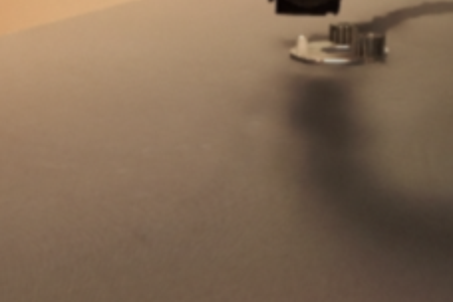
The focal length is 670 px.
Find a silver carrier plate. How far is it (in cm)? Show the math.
Pixel: (318, 52)
Opposite edges: (294, 47), (377, 61)
Size in the image = sqrt((377 - 294)**2 + (61 - 47)**2) = 84 px
True size ~ 11.7 cm
Depth = focal length * true size / size in the image = 670 * 11.7 / 84 = 93.3 cm
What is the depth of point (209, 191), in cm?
52.1
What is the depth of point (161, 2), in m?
1.554
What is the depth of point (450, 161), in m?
0.558
